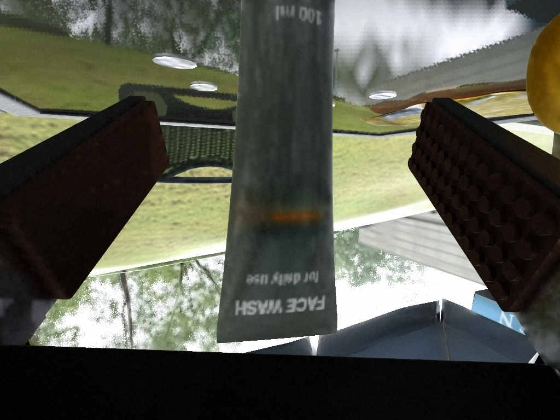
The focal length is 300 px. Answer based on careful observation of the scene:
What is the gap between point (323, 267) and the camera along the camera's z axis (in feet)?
0.40

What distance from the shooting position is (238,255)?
11.6 cm

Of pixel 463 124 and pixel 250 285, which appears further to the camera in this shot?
pixel 250 285

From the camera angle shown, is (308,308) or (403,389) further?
(308,308)

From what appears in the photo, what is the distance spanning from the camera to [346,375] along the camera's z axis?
0.074 ft

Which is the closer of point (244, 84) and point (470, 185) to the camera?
point (470, 185)

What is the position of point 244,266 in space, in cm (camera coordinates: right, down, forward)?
(-1.4, 2.2, 11.6)

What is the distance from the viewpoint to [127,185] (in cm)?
7.1

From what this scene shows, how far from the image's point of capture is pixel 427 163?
0.08 metres

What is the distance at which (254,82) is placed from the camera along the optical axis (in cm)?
10.2

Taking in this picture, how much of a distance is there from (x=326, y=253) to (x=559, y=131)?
4.34 inches

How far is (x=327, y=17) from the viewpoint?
0.10 metres

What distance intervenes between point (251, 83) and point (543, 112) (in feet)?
0.39

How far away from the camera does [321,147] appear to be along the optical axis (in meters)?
0.11

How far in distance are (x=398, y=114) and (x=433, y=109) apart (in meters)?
0.39

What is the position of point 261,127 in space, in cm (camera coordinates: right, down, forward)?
(-0.6, -2.9, 10.4)
